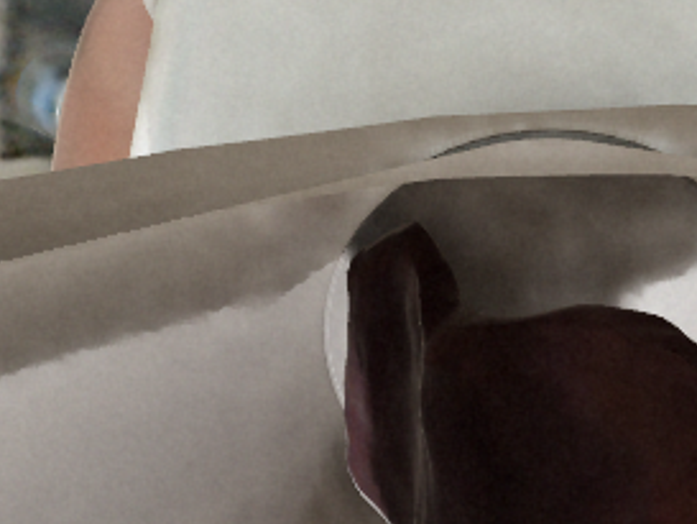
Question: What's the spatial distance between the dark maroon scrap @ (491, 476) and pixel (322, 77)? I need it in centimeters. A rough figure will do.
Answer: around 11cm

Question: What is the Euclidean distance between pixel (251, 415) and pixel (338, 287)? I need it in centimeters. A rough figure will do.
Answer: around 4cm

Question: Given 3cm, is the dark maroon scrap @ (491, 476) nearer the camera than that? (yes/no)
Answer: no

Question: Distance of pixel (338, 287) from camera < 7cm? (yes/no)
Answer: no

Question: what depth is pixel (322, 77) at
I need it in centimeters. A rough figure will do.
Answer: around 13cm

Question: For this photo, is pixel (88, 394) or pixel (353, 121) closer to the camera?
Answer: pixel (88, 394)

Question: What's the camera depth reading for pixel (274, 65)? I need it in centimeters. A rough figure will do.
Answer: around 14cm

